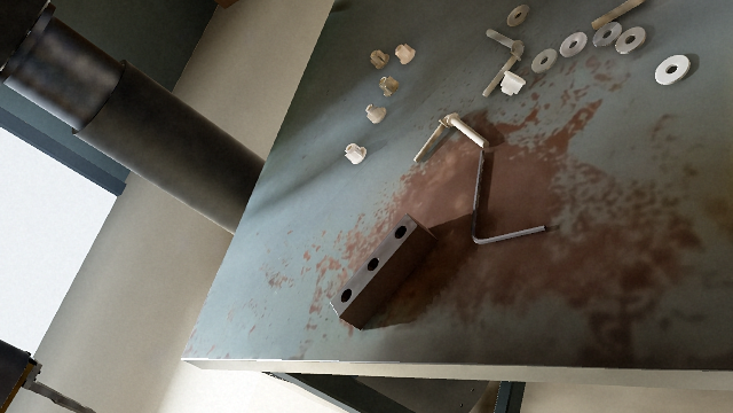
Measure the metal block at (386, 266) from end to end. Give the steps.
True size ~ 12.1 cm
Endpoints: (341, 319), (423, 225)
Size in the image = sqrt((423 - 341)**2 + (319 - 225)**2) = 125 px
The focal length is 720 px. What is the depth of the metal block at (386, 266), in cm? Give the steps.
Distance from the camera = focal length * true size / size in the image = 720 * 12.1 / 125 = 69.7 cm
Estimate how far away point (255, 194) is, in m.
1.045
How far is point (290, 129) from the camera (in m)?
1.080
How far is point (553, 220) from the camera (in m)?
0.607
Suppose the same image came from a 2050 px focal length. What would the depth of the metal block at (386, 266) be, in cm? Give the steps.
Distance from the camera = focal length * true size / size in the image = 2050 * 12.1 / 125 = 198.4 cm
